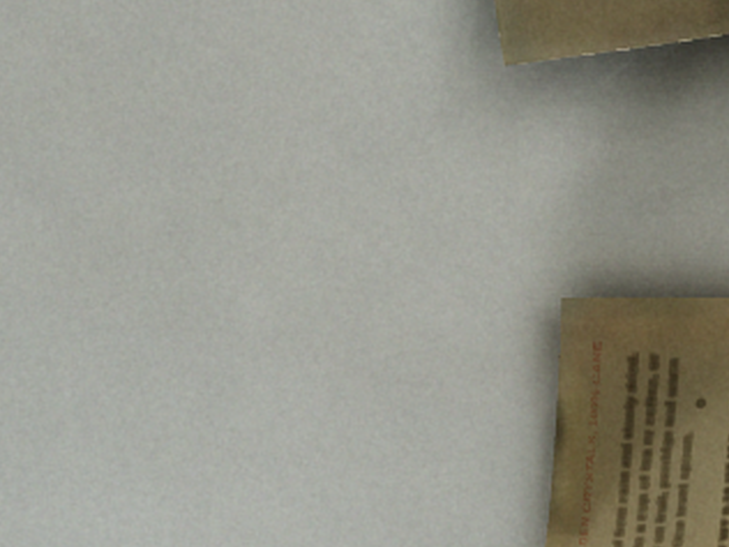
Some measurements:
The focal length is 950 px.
**Question:** Determine whether the brown sugar packet seen at (640, 522) is located at a distance greater than 3 inches from the camera.
**Answer:** Yes.

**Question:** Does the surface at (199, 310) fall at a range of less than 20 inches from the camera?
**Answer:** Yes.

**Question:** Tell me the distance from the camera to the surface at (10, 345). In inches, please. No need to be exact.
**Answer:** 8 inches.

**Question:** Any idea how far the surface at (10, 345) is from the brown sugar packet seen at (640, 522)? In inches, please. No need to be exact.
**Answer:** 5 inches.

**Question:** Straight-line distance, the surface at (268, 518) to the surface at (86, 121)? In inches, please. No need to be exact.
**Answer:** 3 inches.

**Question:** What's the straight distance from the surface at (199, 310) over to the surface at (118, 199)? In inches, please. No need to be exact.
**Answer:** 1 inch.

**Question:** From the camera's point of view, is the surface at (86, 121) more than 10 inches away?
**Answer:** No.

**Question:** what is distance of the surface at (268, 518) to the camera
In inches, please. No need to be exact.
**Answer:** 8 inches.

